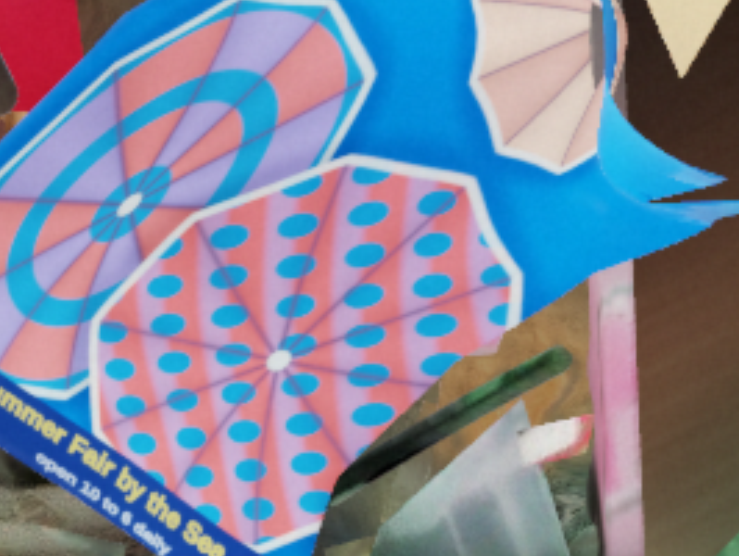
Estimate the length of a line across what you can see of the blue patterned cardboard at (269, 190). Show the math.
Actual span ≈ 16.2 cm
Endpoints: (129, 11), (424, 389)
Apparent span = √((424 - 129)² + (389 - 11)²) = 479 px
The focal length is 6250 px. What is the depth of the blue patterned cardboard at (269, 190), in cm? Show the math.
Distance = focal length · actual span / apparent span = 6250 · 16.2 / 479 = 211.4 cm
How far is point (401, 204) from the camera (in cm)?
200.1
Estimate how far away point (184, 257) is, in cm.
198.4
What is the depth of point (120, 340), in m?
1.976
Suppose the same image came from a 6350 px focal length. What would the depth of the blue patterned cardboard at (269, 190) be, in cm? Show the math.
Distance = focal length · actual span / apparent span = 6350 · 16.2 / 479 = 214.8 cm
